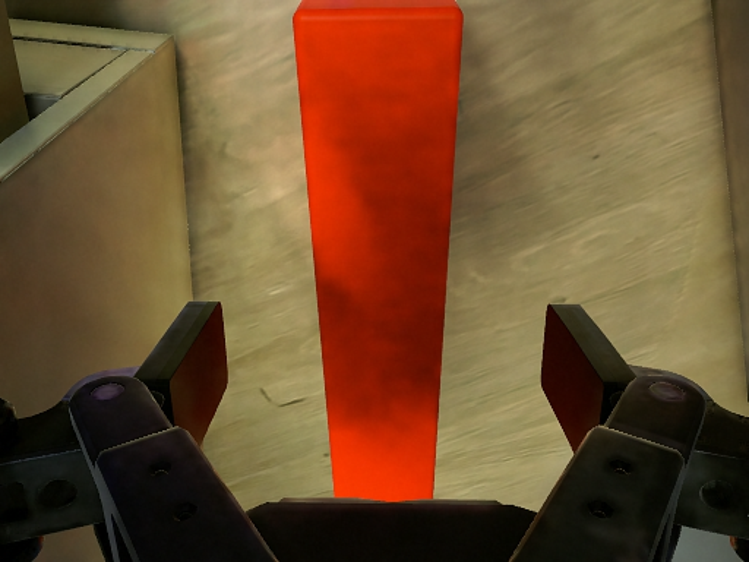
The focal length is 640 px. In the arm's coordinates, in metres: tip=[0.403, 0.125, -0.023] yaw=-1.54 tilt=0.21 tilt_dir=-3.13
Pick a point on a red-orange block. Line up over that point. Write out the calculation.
Red-orange block: pixel (395, 278)
Spot straight below the gripper: (381, 219)
Error right in the picture ~ 0.005 m
Error up in the picture ~ -0.023 m
Picture right, in the arm's axes = (cos(yaw), sin(yaw)) = (cos(-1.54), sin(-1.54)) = (0.031, -1.000)
Picture up, in the arm's axes = (-sin(yaw), cos(yaw)) = (1.000, 0.031)
Move = error right * picture right + error up * picture up = 0.005 * (0.031, -1.000) + (-0.023) * (1.000, 0.031) = (-0.023, -0.006) m
New position = tip + move = (0.403, 0.125) + (-0.023, -0.006) = (0.380, 0.119) m
Distance to move = sqrt((-0.023)**2 + (-0.006)**2) = 0.024 m
Lined up before the move (within 0.02 m)? 0.024 >= 0.02, so no
